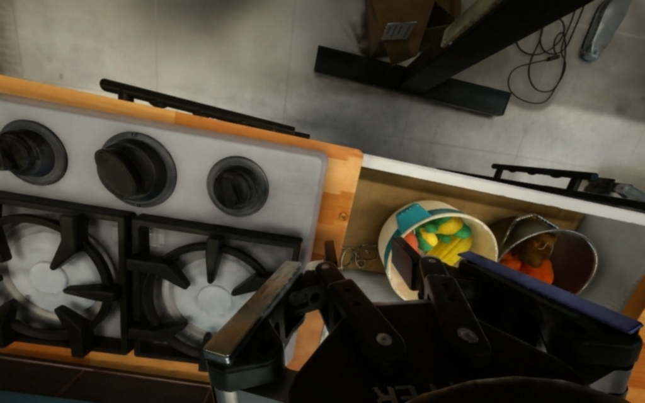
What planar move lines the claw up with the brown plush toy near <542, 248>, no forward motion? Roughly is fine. 0.22 meters to the right, 0.04 meters down.
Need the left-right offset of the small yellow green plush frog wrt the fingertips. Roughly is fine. 0.11 meters to the right.
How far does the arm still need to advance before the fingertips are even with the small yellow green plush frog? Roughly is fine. 0.09 meters.
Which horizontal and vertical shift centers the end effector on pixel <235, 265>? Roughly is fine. 0.11 meters to the left, 0.03 meters down.
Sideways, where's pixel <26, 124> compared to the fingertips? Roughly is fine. 0.25 meters to the left.
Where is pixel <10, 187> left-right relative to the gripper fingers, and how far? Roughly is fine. 0.28 meters to the left.
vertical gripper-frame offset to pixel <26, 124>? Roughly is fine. 0.09 meters up.
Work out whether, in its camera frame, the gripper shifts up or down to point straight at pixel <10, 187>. Up.
